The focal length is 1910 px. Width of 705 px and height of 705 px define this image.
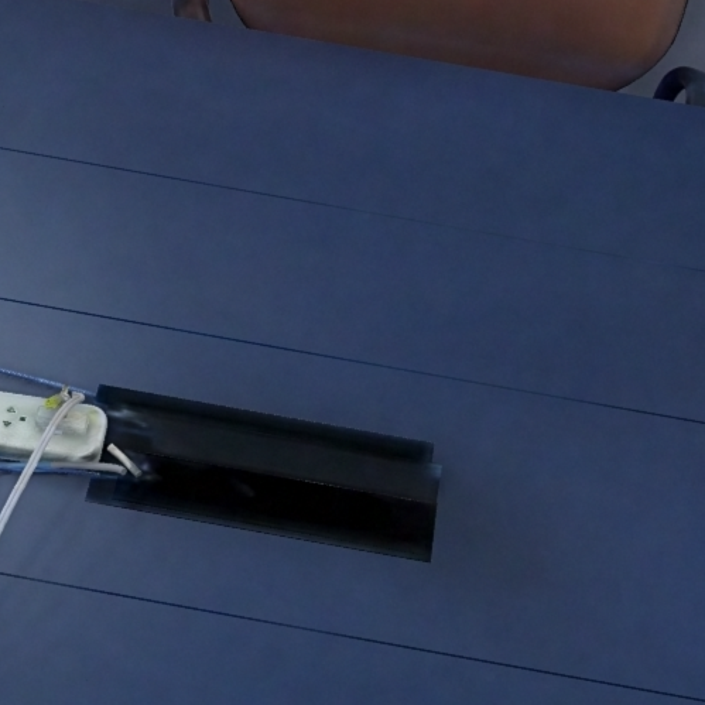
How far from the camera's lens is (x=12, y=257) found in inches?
69.24

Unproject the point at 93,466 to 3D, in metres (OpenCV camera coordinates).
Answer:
(-0.216, 0.095, 1.585)

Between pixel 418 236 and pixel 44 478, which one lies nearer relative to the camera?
pixel 44 478

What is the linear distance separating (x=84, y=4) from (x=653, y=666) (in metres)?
0.94

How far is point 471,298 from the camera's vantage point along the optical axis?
180.1 centimetres

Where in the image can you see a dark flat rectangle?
(96, 488)

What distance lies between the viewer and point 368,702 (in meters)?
1.48

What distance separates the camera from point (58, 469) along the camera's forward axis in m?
1.59

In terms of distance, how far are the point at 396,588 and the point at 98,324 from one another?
1.236ft

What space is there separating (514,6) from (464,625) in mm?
933

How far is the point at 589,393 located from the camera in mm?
1739

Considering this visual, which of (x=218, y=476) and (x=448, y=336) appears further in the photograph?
(x=448, y=336)

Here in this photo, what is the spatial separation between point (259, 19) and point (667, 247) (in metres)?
0.60

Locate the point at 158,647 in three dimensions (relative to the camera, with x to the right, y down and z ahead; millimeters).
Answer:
(-152, 232, 1491)

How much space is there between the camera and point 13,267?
175.0 cm

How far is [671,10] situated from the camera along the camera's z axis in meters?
2.21

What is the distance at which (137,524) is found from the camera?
157.0 cm

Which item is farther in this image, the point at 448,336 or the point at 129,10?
the point at 129,10
